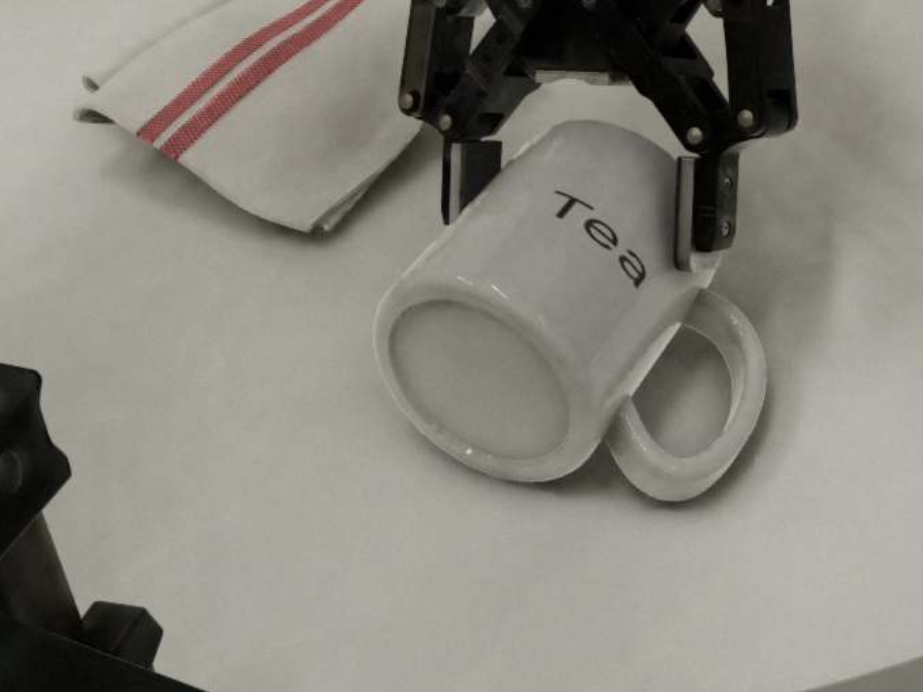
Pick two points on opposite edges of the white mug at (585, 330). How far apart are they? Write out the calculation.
Actual size ≈ 11.6 cm
Opposite edges: (461, 213), (730, 466)
Size in pixels = sqrt((730 - 461)^2 + (466 - 213)^2) = 369 px
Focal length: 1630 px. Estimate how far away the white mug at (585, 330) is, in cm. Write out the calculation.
Depth = focal length * actual size / size in pixels = 1630 * 11.6 / 369 = 51.2 cm
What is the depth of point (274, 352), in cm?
60.0
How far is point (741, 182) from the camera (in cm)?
66.4
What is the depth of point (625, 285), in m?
0.51
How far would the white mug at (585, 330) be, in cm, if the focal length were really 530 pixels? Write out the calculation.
Depth = focal length * actual size / size in pixels = 530 * 11.6 / 369 = 16.7 cm
